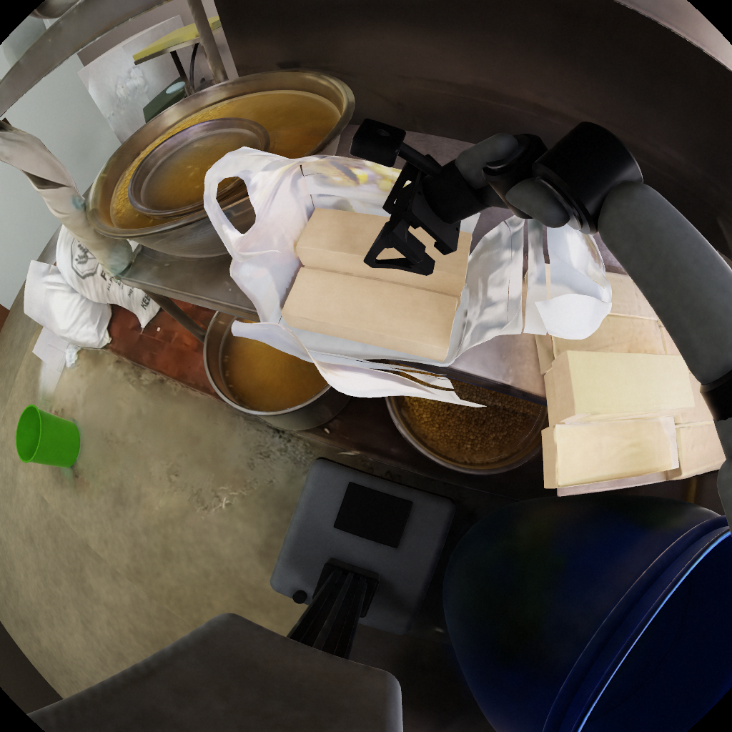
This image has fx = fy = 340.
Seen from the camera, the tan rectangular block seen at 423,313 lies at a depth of 412 millimeters.
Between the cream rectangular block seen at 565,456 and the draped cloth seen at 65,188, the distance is 826 millimeters.
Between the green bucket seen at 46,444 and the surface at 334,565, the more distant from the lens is the green bucket seen at 46,444.
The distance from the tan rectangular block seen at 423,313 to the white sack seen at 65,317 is 1565 millimeters.
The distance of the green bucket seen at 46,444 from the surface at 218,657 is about 1647 millimeters.
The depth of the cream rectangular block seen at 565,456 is 338 millimeters.
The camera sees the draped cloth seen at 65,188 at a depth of 333 millimeters.
